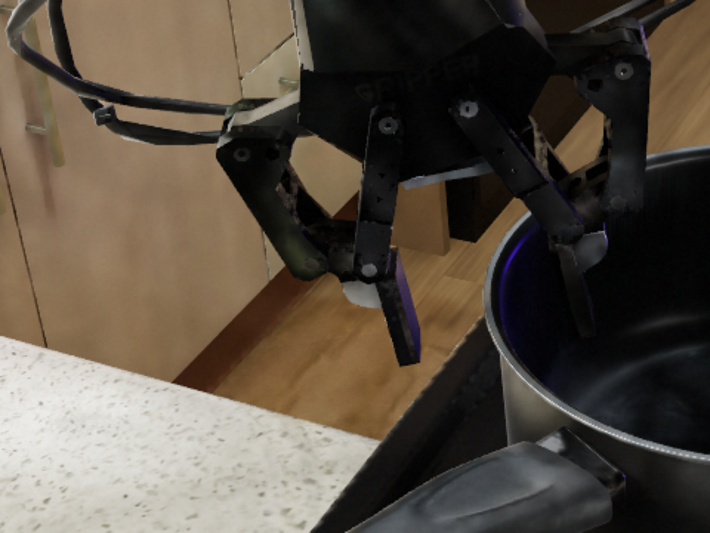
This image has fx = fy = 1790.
**Find the real distance, not the image one, between the point at [364, 274] and the point at [509, 532]. Measure in meters. Round it.**
Roughly 0.1 metres.

**What distance is the point at [230, 196] from the camera at? Measure in meters. Round it.**
I'd estimate 2.1 metres.

**Estimate the depth separation of the point at [49, 135] relative to the point at [364, 274]. Measure in meters. Round it.**
Roughly 1.2 metres.

**Which sits further from the lens, the point at [302, 296] or the point at [509, 532]?**
I think the point at [302, 296].

